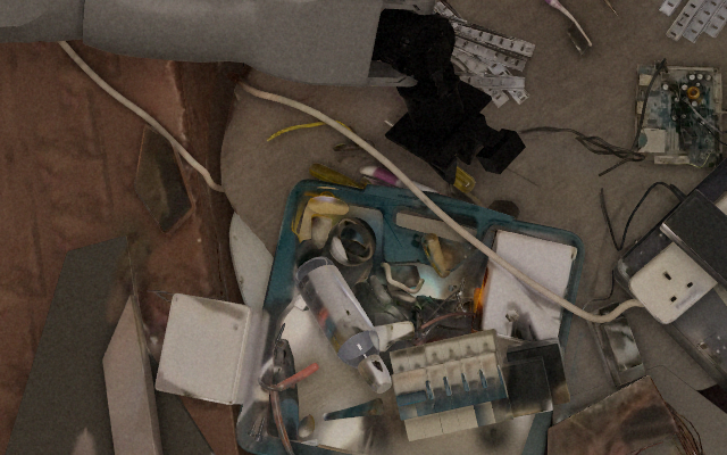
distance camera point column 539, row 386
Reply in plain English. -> Depth: 1.29 metres.
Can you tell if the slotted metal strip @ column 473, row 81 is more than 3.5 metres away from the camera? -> no
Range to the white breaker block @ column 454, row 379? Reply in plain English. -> 1.29 metres from the camera.
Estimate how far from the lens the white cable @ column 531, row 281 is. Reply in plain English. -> It's 1.33 metres away.
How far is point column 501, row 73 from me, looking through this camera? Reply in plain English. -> I'd say 1.44 metres.
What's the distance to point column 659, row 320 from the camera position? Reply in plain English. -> Roughly 1.27 metres.
